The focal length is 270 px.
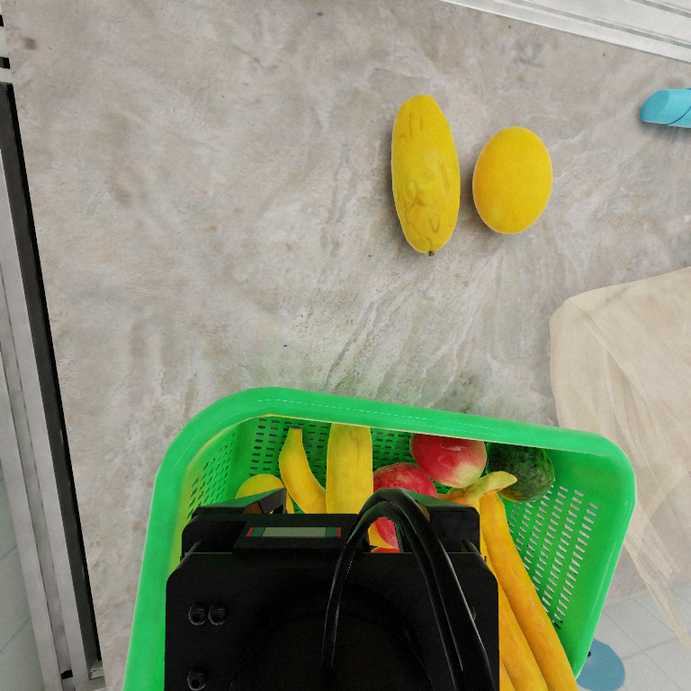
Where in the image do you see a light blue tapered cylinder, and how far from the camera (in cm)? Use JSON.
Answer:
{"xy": [674, 103], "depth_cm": 28.0}

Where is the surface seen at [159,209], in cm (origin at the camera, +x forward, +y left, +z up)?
(22.0, 15.0, 11.0)

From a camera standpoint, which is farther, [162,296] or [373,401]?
[162,296]

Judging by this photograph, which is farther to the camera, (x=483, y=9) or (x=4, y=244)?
(x=483, y=9)

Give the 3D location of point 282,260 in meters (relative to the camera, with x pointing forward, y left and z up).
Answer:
(0.245, 0.056, 0.076)

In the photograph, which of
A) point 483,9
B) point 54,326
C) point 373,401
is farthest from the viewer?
point 483,9

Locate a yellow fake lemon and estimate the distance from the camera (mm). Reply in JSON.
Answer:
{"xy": [525, 174], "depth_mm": 221}

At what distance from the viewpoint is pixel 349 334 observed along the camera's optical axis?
0.875 feet

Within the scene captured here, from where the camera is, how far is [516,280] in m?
0.30

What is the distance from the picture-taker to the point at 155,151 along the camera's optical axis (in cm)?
21.4

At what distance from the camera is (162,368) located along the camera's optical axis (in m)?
0.24

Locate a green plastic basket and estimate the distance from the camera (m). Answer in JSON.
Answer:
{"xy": [209, 431], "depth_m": 0.151}

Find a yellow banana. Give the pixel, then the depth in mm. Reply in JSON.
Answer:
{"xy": [311, 497], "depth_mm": 242}

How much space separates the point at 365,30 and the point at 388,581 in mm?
376

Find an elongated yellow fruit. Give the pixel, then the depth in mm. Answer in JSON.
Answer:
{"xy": [417, 146], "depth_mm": 213}

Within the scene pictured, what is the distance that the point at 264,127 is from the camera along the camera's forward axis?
228 millimetres

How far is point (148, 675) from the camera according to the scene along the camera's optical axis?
0.17 meters

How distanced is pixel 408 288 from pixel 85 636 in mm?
498

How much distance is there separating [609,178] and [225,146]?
0.41 meters

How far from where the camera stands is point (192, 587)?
0.08m

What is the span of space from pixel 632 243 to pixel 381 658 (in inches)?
18.40

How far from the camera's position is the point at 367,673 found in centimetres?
6.1
